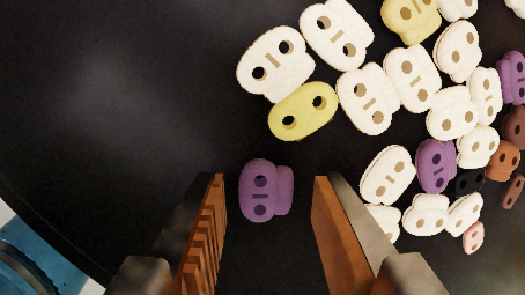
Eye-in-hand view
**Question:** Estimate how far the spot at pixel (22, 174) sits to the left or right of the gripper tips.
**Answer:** left 9.9 cm

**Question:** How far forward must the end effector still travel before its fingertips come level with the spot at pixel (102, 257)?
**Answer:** about 0.9 cm

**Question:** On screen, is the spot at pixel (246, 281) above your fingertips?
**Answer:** no

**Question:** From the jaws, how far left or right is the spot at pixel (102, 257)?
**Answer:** left 6.8 cm

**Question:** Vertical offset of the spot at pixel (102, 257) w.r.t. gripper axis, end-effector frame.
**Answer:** down 3.6 cm

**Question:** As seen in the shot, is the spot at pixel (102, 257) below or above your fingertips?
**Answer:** below

